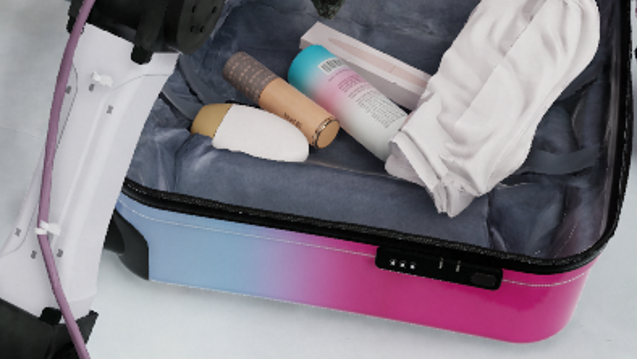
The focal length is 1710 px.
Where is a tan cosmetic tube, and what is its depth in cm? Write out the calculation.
Position in the image: (286, 96)
Edge pixels: (264, 87), (333, 138)
Span in the image = √((333 - 264)² + (138 - 87)²) = 86 px
Actual span ≈ 7.6 cm
Distance from the camera = focal length · actual span / span in the image = 1710 · 7.6 / 86 = 151.1 cm
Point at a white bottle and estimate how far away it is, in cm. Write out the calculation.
Position in the image: (240, 130)
Edge pixels: (220, 124), (308, 143)
Span in the image = √((308 - 220)² + (143 - 124)²) = 90 px
Actual span ≈ 7.7 cm
Distance from the camera = focal length · actual span / span in the image = 1710 · 7.7 / 90 = 146.3 cm
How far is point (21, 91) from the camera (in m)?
1.515
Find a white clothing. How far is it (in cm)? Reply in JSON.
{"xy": [495, 112], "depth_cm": 139.8}
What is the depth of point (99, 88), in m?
1.112
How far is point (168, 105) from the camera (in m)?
1.455
